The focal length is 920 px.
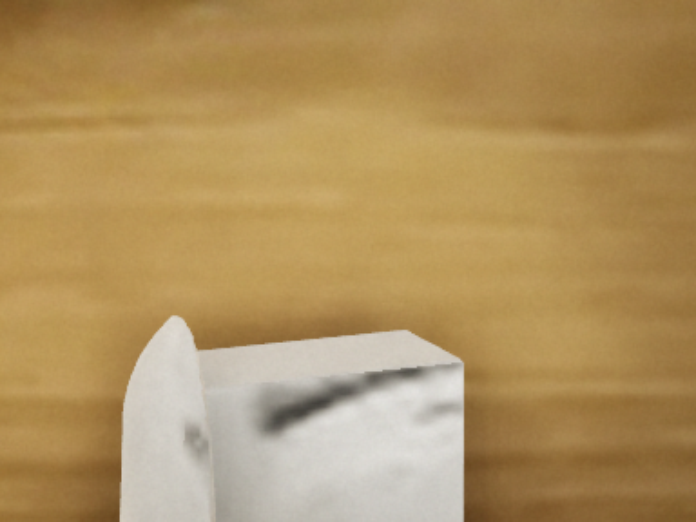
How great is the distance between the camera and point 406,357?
0.082 m

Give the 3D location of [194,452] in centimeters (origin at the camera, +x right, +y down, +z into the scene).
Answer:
(-1.2, 1.5, 7.1)

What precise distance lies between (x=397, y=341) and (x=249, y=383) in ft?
0.060

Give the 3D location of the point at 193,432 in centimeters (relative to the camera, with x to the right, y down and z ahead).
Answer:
(-1.2, 1.3, 7.1)

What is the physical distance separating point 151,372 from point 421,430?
24 mm

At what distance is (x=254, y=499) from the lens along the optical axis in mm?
76

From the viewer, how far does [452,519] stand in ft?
0.273

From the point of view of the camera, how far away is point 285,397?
0.250 ft

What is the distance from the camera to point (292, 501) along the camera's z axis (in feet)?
0.255

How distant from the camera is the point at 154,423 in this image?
7.3cm

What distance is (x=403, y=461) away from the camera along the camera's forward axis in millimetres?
81

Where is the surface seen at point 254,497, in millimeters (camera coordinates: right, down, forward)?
(-8, 20, 76)

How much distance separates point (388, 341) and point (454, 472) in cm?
1.4

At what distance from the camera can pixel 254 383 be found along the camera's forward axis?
7.5 cm

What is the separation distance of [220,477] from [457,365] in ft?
0.074

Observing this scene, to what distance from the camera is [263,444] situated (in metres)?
0.076
